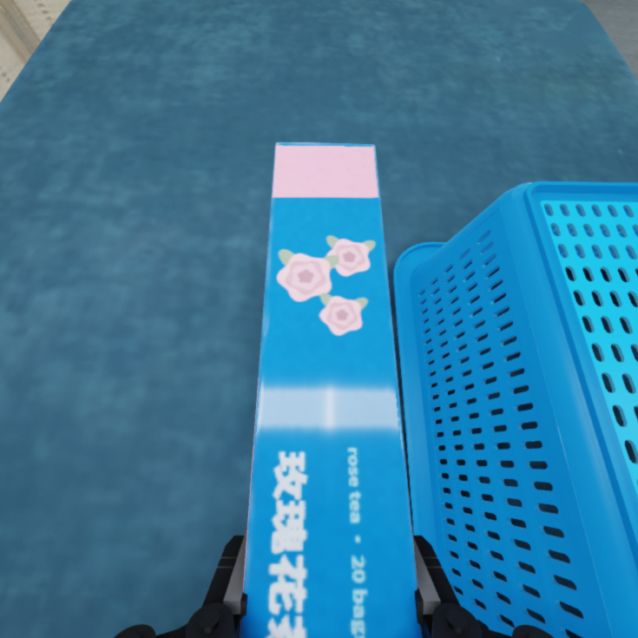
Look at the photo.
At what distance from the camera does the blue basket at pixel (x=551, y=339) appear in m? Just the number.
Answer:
0.131
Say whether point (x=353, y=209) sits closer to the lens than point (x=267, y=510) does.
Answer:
no
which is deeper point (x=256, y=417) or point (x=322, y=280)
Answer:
point (x=322, y=280)
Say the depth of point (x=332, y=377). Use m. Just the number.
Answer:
0.121
